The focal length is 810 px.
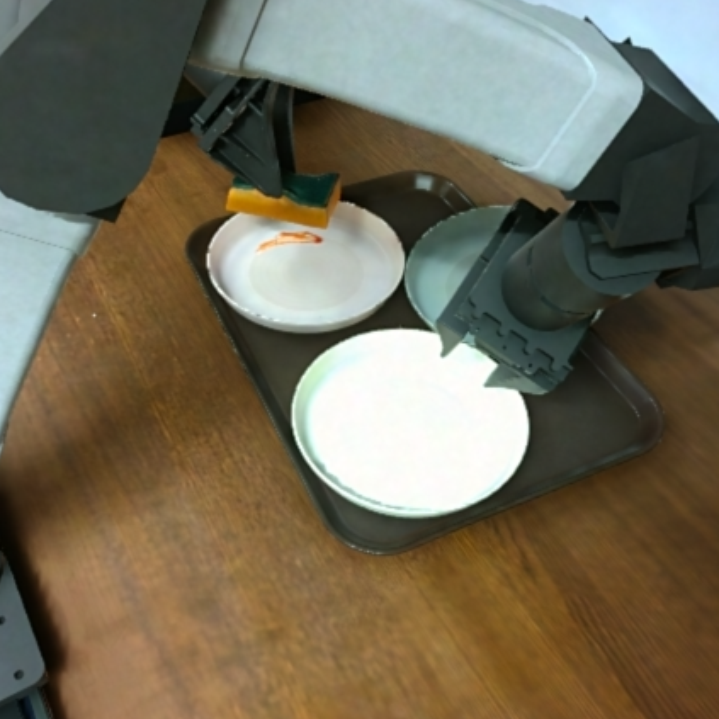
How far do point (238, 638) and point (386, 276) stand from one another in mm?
376

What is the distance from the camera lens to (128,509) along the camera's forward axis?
0.59 m

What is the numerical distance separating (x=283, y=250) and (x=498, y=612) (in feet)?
1.34

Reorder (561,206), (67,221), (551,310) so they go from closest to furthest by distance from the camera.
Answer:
(67,221), (551,310), (561,206)

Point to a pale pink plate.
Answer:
(318, 296)

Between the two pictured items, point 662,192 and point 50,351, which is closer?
point 662,192

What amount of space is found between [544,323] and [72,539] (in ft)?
1.19

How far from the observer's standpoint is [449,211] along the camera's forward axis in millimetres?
854

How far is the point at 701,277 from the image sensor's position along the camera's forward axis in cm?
43.0

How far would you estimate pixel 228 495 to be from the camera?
0.60 meters

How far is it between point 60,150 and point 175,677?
35.9 centimetres

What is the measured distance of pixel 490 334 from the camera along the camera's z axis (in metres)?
0.52

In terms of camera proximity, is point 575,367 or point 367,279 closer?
point 575,367

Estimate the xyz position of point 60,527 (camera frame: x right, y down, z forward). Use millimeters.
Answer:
(-217, 122, 580)

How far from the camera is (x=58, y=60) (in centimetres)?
25.7

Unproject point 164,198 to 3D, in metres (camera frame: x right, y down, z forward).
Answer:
(-0.207, -0.171, 0.855)

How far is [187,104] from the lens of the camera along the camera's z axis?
91.0cm

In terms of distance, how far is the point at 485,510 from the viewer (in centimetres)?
58.9

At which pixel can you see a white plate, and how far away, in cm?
(390,458), 62.8 cm
